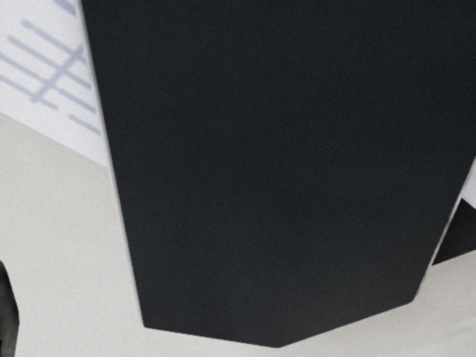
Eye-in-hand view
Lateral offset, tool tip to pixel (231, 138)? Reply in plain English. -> Relative to the jaws, the side-to-side position of pixel (231, 138) is 0.5 in to the left.
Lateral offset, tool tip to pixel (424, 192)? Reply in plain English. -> Relative to the jaws, the side-to-side position of pixel (424, 192) is 1.2 in to the right.
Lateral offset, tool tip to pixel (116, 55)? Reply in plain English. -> Relative to the jaws, the side-to-side position of pixel (116, 55) is 1.3 in to the left.
